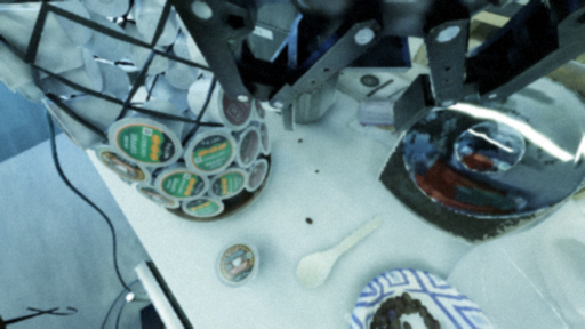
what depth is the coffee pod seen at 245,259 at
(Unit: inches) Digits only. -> 9.6
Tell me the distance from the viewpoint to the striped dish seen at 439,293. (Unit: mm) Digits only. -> 240
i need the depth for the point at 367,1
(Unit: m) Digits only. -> 0.064
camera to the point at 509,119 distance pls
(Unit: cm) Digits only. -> 17.8
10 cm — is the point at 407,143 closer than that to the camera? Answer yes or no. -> No
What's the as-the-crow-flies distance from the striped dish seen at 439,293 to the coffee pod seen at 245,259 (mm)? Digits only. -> 224
